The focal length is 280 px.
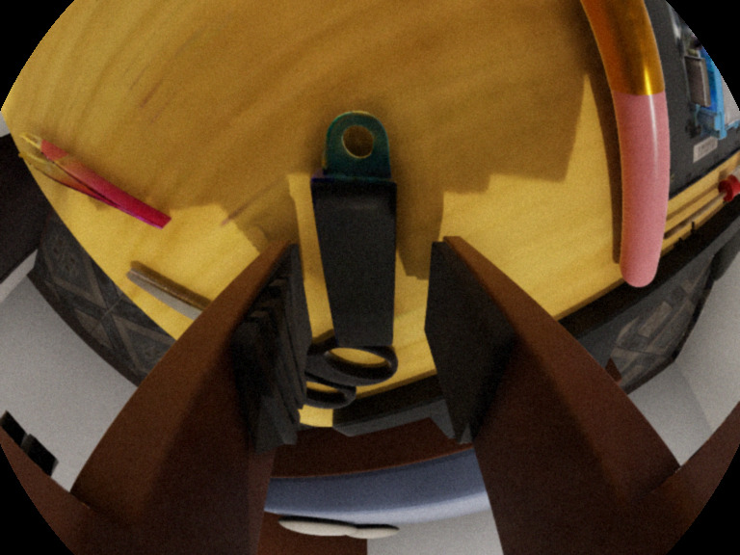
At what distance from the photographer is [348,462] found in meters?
1.16

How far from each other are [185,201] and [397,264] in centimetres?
6.4

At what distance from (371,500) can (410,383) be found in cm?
126.5

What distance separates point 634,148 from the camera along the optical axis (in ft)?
0.14

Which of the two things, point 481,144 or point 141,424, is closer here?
point 141,424

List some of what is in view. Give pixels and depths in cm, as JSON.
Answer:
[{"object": "large pink brush", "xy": [642, 150], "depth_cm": 4.1}, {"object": "black usb stick", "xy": [365, 262], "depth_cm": 6.8}, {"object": "tweezers", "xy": [73, 173], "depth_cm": 4.6}, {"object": "screwdriver", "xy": [678, 225], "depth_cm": 6.3}]

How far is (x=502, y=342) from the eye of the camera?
31 millimetres

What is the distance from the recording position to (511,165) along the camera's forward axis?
6.2 cm

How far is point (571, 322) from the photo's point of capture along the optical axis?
94 mm

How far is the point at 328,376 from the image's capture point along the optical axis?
0.10 meters

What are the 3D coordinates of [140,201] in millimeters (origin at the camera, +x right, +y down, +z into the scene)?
(-69, -23, 61)

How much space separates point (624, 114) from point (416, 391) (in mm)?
124

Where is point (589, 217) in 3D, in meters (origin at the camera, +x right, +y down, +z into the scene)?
(0.072, -0.020, 0.070)

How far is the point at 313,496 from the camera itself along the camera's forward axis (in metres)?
1.09

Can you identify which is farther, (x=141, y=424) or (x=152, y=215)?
(x=152, y=215)

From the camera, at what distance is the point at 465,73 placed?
1.91 inches

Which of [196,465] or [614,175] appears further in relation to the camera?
[614,175]

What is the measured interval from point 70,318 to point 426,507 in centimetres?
204.6
